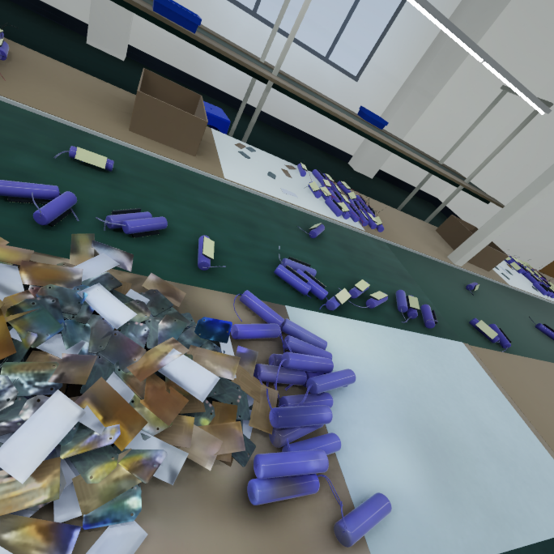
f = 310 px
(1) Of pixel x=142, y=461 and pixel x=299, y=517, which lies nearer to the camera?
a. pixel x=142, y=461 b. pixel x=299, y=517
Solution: a
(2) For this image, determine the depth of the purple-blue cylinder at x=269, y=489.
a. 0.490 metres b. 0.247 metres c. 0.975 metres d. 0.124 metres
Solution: b
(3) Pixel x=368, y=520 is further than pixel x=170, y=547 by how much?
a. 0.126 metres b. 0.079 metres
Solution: b
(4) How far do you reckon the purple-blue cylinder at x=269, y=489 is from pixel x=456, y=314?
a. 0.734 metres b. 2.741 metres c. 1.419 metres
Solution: a
